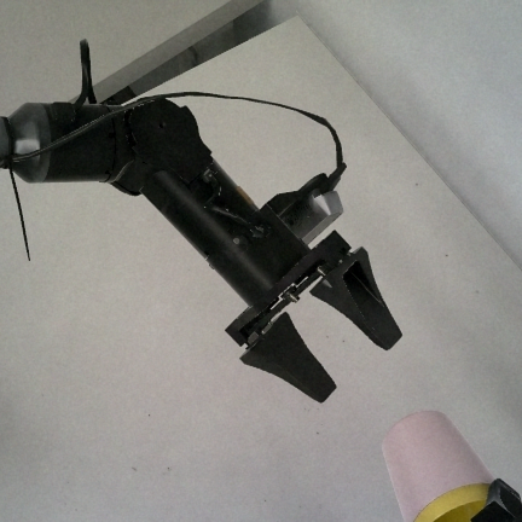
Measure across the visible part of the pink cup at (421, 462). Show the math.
True span: about 6.2 cm
Endpoints: (390, 478), (467, 440)
Span in the image = sqrt((467 - 390)^2 + (478 - 440)^2) = 86 px
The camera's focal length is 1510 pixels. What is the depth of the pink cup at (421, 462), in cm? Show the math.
Depth = focal length * true span / span in the image = 1510 * 6.2 / 86 = 108.9 cm
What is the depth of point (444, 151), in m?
1.47
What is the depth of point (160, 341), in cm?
140.9
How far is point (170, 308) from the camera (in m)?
1.43
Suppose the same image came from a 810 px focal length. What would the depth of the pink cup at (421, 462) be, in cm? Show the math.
Depth = focal length * true span / span in the image = 810 * 6.2 / 86 = 58.4 cm
